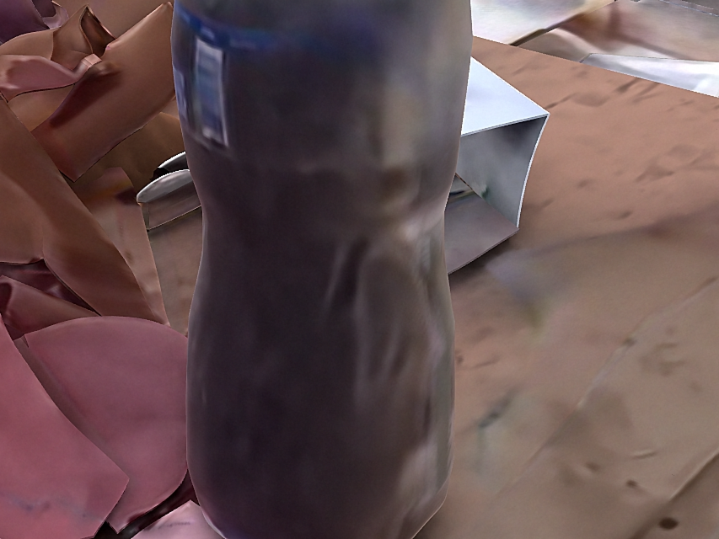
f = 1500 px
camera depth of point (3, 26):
739 mm
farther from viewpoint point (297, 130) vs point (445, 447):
point (445, 447)
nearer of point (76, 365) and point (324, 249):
point (324, 249)
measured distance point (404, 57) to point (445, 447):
140 mm
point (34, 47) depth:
673 mm
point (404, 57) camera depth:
372 mm
